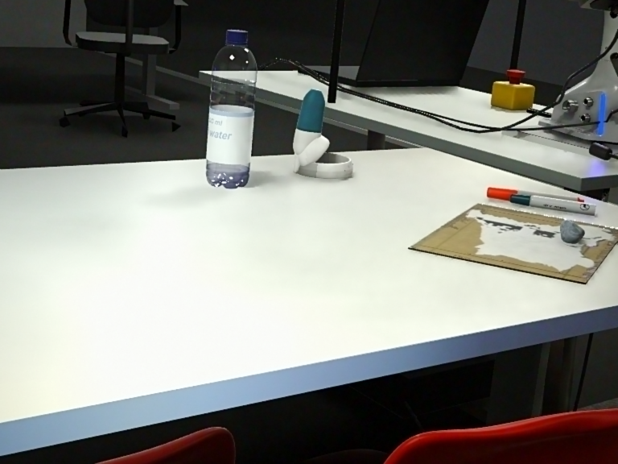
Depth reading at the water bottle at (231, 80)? 144 centimetres
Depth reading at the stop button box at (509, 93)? 237 centimetres
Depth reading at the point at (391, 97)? 242 centimetres
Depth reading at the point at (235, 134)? 146 centimetres
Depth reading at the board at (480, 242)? 132 centimetres
